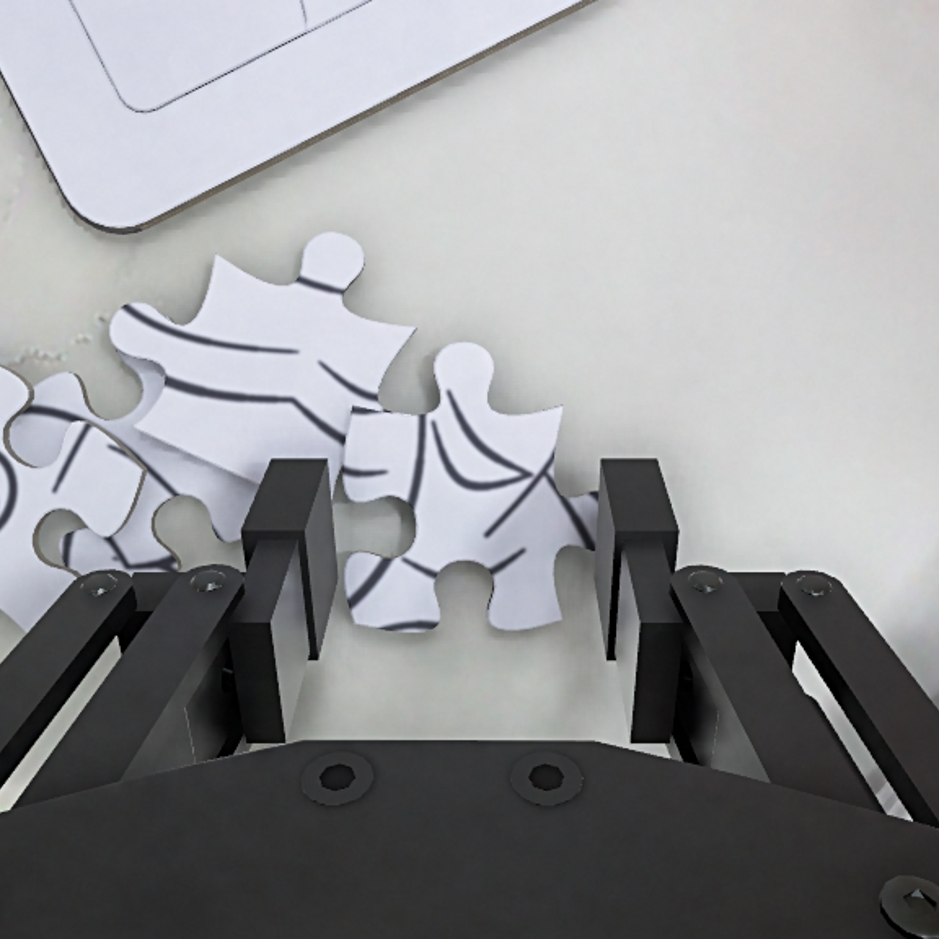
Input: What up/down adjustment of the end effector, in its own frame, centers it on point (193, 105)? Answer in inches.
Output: up by 1.8 in
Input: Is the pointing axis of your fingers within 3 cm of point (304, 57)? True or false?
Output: false
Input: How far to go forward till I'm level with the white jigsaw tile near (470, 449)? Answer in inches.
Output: 0.4 in
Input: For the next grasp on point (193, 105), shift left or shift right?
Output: left
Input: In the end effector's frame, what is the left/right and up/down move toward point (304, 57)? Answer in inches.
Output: left by 0.8 in, up by 2.0 in
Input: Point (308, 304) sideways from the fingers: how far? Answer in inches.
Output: left by 0.8 in
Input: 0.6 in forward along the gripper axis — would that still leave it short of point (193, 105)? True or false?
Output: true
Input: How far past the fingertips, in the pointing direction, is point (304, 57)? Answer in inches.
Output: 1.2 in
